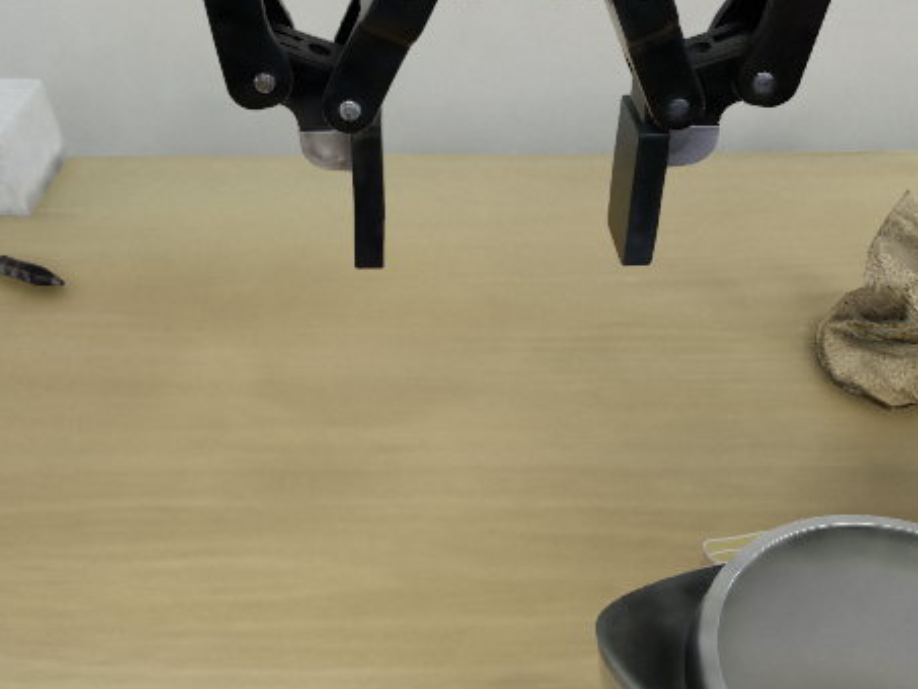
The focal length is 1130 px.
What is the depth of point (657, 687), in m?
0.22
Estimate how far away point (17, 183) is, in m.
0.69
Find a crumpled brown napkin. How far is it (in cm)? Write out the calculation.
Position in the image: (914, 345)
Endpoints: (888, 214), (895, 408)
Size in the image = sqrt((895 - 888)^2 + (408 - 214)^2) = 194 px
Physical size: about 9.5 cm
Distance from the camera = focal length * physical size / size in the image = 1130 * 9.5 / 194 = 55.3 cm
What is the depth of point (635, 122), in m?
0.26
